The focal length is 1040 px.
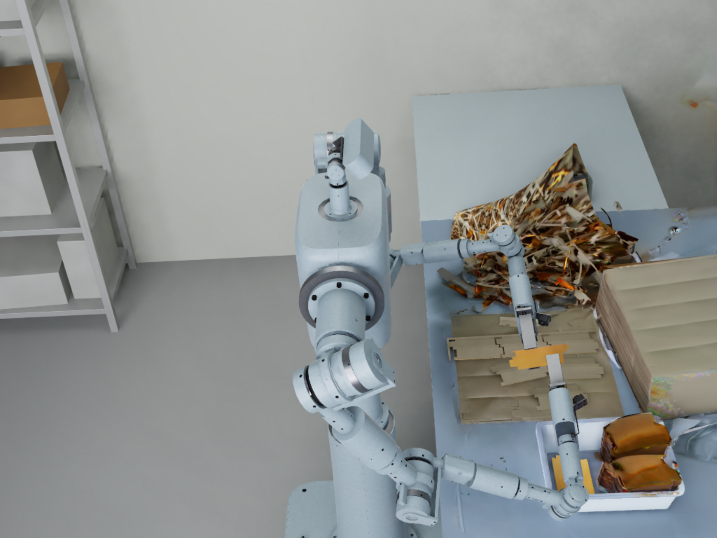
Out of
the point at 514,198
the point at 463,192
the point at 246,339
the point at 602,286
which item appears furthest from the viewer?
the point at 246,339

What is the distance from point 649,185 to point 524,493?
1.524m

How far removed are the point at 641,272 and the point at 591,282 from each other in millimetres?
198

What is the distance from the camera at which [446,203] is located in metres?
3.364

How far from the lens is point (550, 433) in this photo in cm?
248.7

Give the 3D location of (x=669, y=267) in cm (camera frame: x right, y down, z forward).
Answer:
(83.9, -0.5, 280.6)

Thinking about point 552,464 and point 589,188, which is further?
point 589,188

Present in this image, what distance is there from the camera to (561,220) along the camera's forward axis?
9.900ft

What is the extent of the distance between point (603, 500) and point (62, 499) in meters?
1.928

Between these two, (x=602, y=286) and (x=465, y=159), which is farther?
(x=465, y=159)

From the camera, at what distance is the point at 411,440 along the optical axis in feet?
11.676

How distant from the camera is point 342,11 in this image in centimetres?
373.2

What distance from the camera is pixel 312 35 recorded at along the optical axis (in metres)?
3.791

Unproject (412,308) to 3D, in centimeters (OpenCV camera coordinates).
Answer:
(21.2, 15.6, 409.9)

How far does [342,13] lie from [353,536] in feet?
6.369

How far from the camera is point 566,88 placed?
12.773ft

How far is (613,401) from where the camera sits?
8.638 feet

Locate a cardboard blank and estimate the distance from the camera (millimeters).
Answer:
(527,359), 2423 millimeters
